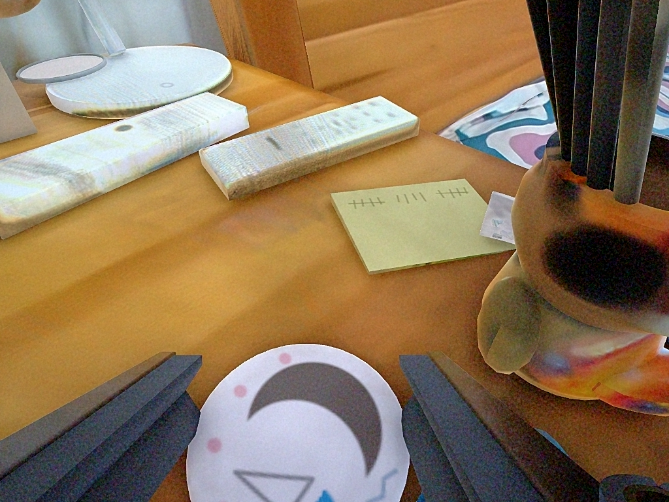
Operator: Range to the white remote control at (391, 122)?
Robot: 25.6 cm
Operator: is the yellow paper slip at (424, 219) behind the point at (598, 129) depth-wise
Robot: Yes
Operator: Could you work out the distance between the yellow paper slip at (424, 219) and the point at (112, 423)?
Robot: 15.9 cm
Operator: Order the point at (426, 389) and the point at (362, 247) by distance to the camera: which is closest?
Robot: The point at (426, 389)
